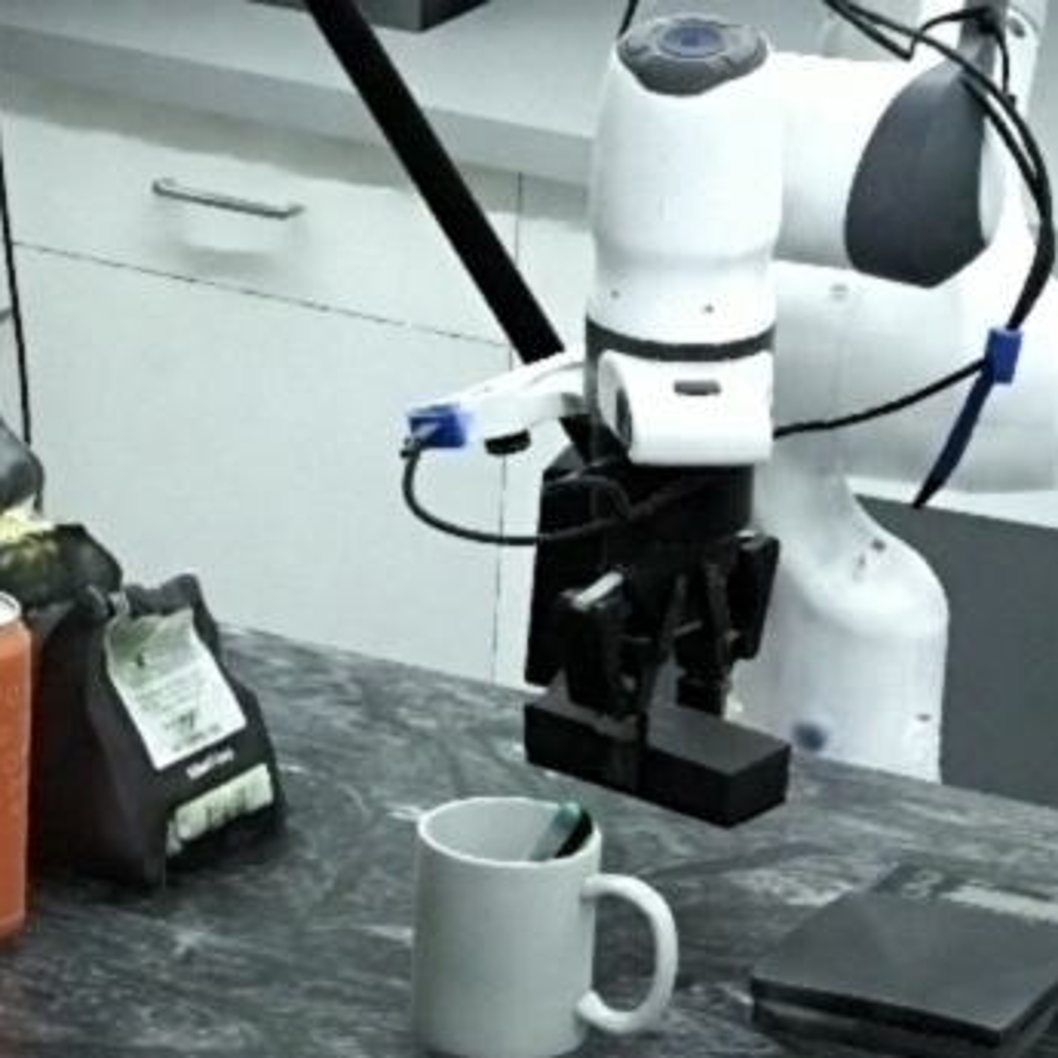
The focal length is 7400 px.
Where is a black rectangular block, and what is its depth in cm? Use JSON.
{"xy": [743, 777], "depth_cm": 344.0}
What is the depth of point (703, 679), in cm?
349.2
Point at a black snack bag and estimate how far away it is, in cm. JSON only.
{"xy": [148, 743], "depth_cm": 343.7}
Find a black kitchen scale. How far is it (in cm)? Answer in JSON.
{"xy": [900, 958], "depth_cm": 334.2}
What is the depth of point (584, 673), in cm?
342.1
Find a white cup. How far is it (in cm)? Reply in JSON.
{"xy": [479, 949], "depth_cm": 325.1}
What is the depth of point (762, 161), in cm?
335.1
